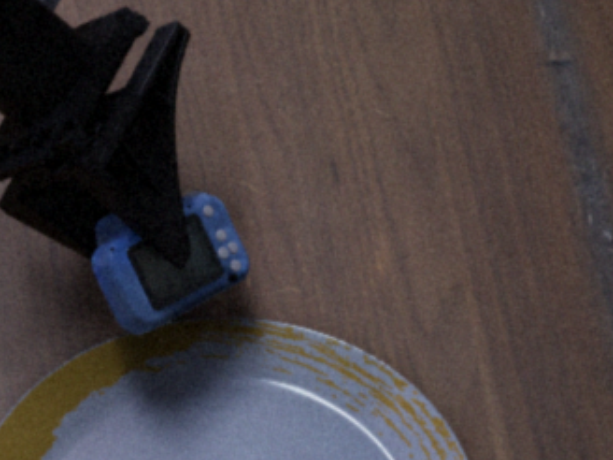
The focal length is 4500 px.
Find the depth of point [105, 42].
approx. 2.28 meters
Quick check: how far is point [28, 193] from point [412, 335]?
approx. 0.22 meters
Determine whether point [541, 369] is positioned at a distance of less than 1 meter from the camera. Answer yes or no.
no
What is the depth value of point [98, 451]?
approx. 2.31 meters
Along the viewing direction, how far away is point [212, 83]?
approx. 2.47 meters
